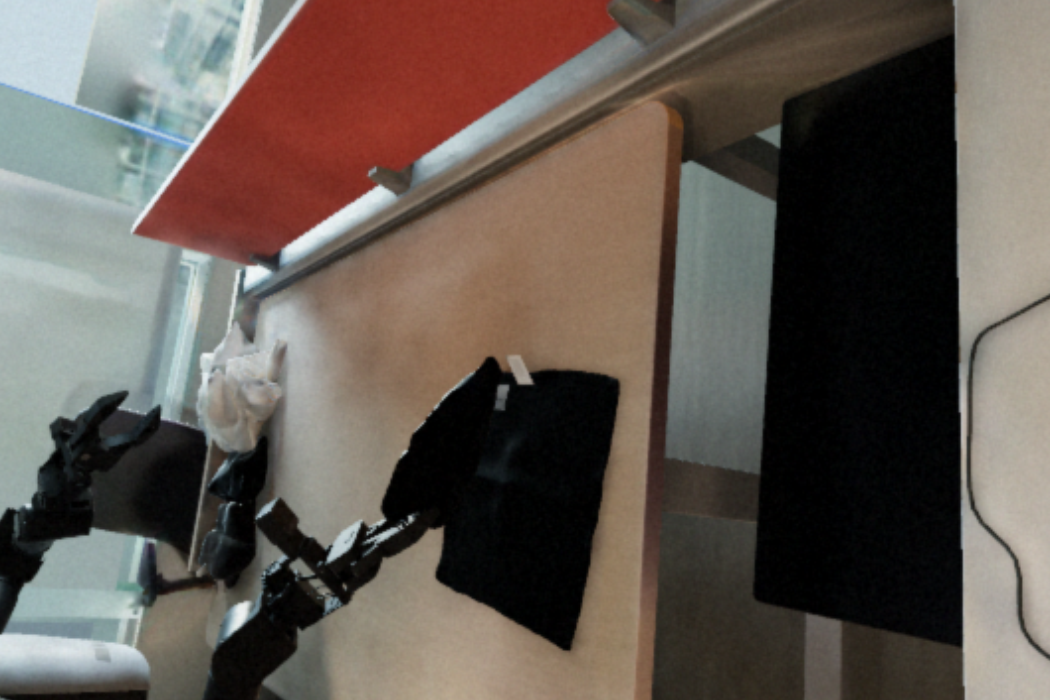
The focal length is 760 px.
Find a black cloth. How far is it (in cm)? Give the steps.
Position in the image: (442, 439)
Edges: (413, 513), (491, 357)
Size in pixels = √((491 − 413)² + (513 − 357)²) = 174 px
Real size ≈ 23.4 cm
Distance = focal length × real size / size in pixels = 760 × 23.4 / 174 = 102.2 cm
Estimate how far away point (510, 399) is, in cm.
106.1
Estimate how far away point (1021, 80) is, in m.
0.579
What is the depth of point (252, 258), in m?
1.902
